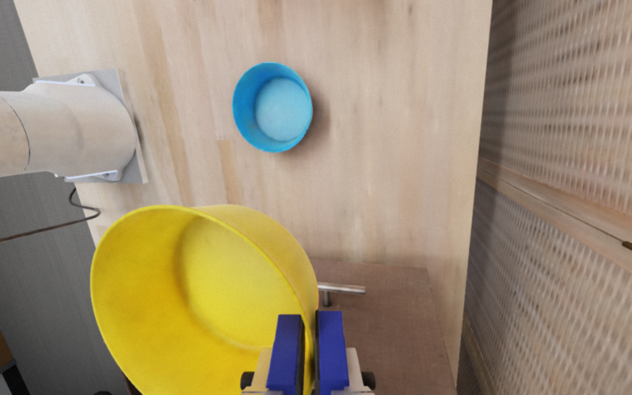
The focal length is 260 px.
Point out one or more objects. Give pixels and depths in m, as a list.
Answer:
- blue bowl (268, 103): 0.396 m

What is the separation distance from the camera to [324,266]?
382 mm

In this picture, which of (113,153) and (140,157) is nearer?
(113,153)

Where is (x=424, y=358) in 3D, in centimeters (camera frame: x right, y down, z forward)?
(9.3, 13.8, 22.2)

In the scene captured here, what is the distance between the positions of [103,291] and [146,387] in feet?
0.18

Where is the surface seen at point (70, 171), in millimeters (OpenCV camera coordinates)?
(-389, -41, 412)

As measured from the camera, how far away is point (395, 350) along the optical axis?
0.763ft

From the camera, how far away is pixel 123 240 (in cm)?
12.5

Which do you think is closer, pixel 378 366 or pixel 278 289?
pixel 278 289

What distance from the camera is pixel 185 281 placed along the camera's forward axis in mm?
168

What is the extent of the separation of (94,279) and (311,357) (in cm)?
11.2

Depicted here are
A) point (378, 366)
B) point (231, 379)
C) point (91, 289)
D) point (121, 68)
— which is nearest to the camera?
point (91, 289)

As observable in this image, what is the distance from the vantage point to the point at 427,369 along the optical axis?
0.21m

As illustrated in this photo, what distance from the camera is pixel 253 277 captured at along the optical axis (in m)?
0.15

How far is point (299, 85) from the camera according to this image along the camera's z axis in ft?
1.24

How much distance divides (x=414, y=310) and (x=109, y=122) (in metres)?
0.53

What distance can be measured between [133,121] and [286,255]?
0.50 m

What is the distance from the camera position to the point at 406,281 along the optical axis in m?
0.33
